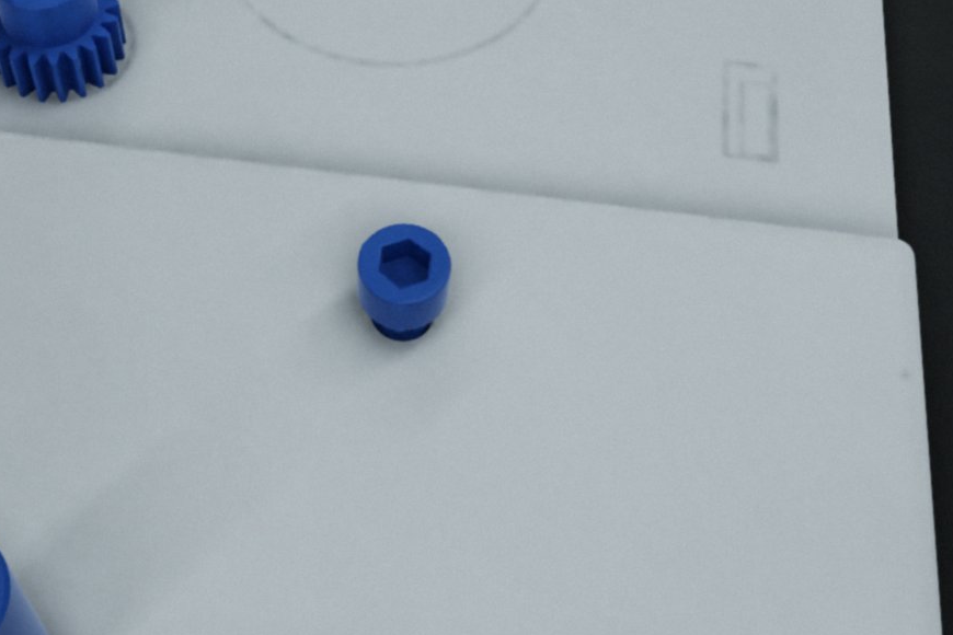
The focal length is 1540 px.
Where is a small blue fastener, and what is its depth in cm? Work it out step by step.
Location: (395, 266)
Opposite edges: (357, 282), (449, 282)
Size in pixels = 449 − 357 = 92 px
Physical size ≈ 1.3 cm
Distance = focal length × physical size / size in pixels = 1540 × 1.3 / 92 = 21.8 cm
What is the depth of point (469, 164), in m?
0.252
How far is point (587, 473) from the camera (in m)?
0.209
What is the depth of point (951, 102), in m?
0.272
